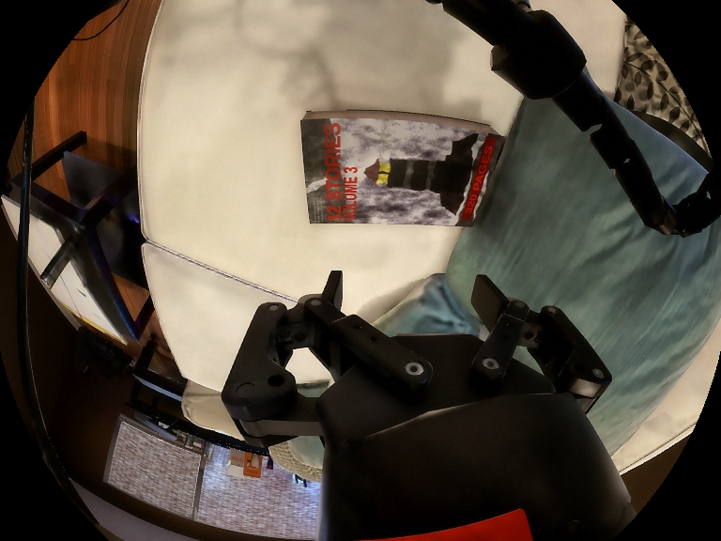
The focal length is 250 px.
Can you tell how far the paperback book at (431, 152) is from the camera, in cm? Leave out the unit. 19
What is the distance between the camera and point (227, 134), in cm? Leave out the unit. 20
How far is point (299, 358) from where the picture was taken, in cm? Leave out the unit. 57
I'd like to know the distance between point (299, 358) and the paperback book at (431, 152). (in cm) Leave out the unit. 53
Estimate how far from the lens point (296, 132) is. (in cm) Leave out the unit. 20
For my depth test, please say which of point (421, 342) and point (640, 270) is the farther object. point (640, 270)
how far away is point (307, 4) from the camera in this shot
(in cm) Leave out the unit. 12
